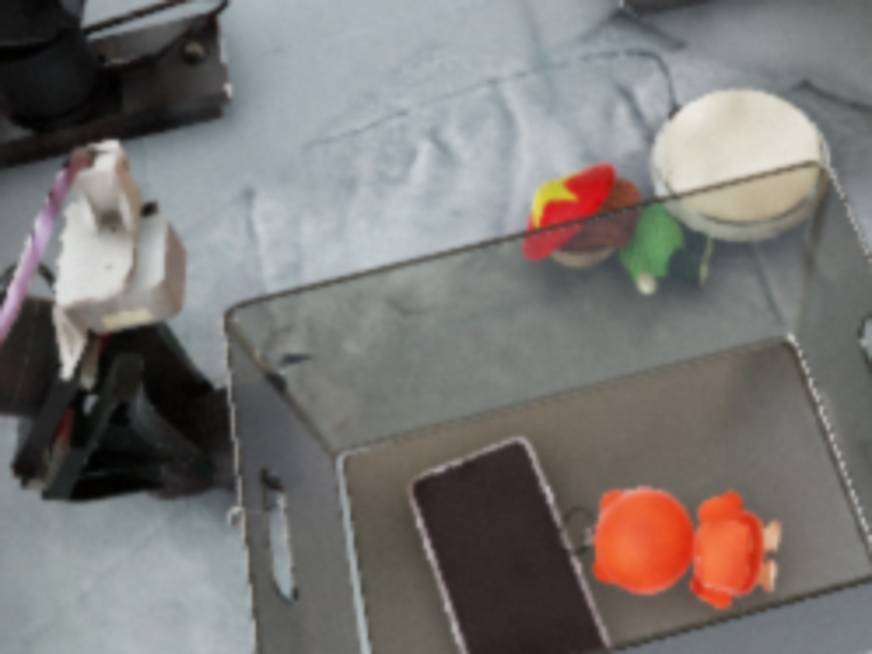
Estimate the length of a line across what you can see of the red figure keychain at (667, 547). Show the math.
True size ≈ 4.2 cm
Opposite edges: (666, 587), (670, 497)
Size in the image = √((670 - 666)² + (587 - 497)²) = 90 px
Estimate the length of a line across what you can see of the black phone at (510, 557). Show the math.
True size ≈ 6.8 cm
Opposite edges: (438, 582), (570, 538)
Size in the image = √((570 - 438)² + (582 - 538)²) = 139 px
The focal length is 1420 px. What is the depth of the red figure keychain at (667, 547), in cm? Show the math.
Distance = focal length · true size / size in the image = 1420 · 4.2 / 90 = 66.3 cm
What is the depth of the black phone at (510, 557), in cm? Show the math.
Distance = focal length · true size / size in the image = 1420 · 6.8 / 139 = 69.5 cm
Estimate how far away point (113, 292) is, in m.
0.582
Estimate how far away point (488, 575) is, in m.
0.694
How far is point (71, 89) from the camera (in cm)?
85.7
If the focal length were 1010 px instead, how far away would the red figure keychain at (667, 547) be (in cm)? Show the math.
Distance = focal length · true size / size in the image = 1010 · 4.2 / 90 = 47.1 cm
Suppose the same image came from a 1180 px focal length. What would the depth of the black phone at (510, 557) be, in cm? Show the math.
Distance = focal length · true size / size in the image = 1180 · 6.8 / 139 = 57.7 cm
